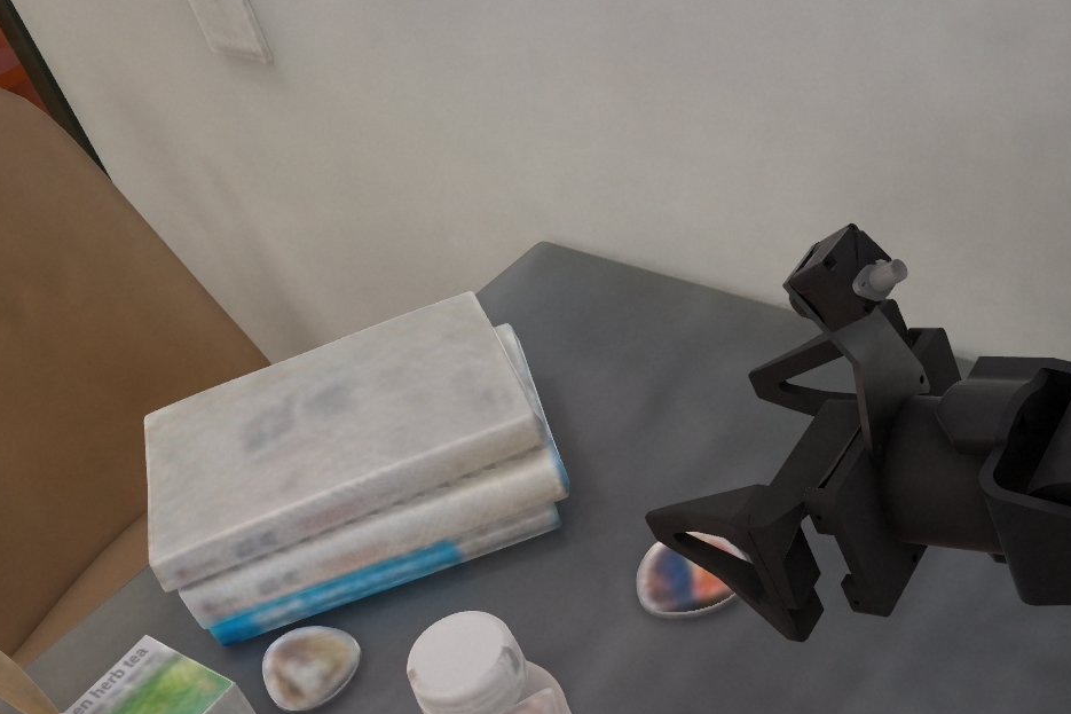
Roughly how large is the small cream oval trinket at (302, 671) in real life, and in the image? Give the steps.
Actual size ~ 5.6 cm
Edges: (269, 694), (353, 638)
Size in pixels = sqrt((353 - 269)**2 + (694 - 638)**2) = 101 px
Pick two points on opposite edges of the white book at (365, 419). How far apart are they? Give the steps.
Actual size ~ 23.2 cm
Edges: (148, 506), (511, 362)
Size in pixels = sqrt((511 - 148)**2 + (506 - 362)**2) = 391 px
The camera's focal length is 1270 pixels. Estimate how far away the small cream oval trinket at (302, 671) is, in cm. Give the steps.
Distance = focal length * actual size / size in pixels = 1270 * 5.6 / 101 = 70.4 cm
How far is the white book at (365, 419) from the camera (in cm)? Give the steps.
Distance = focal length * actual size / size in pixels = 1270 * 23.2 / 391 = 75.4 cm
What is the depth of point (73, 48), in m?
1.38
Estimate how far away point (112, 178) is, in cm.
154.3
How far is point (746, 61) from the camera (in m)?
0.79
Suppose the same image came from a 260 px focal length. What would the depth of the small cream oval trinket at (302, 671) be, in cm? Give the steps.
Distance = focal length * actual size / size in pixels = 260 * 5.6 / 101 = 14.4 cm
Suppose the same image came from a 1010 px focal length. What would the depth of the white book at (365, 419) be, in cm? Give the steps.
Distance = focal length * actual size / size in pixels = 1010 * 23.2 / 391 = 59.9 cm
